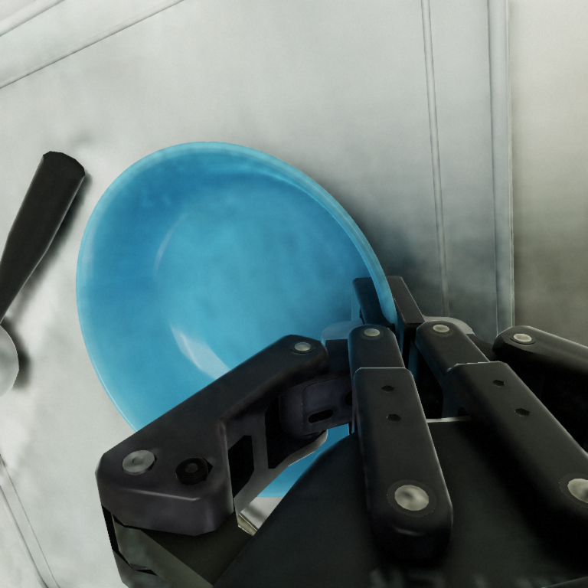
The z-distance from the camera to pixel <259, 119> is 18.2 centimeters.
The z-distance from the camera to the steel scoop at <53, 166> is 21.4 centimeters.
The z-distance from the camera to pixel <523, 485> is 7.9 centimeters.
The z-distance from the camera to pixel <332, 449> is 9.8 centimeters.
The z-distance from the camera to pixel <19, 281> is 25.2 centimeters.
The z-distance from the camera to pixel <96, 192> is 22.9 centimeters.
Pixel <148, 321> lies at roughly 20.4 centimeters from the camera.
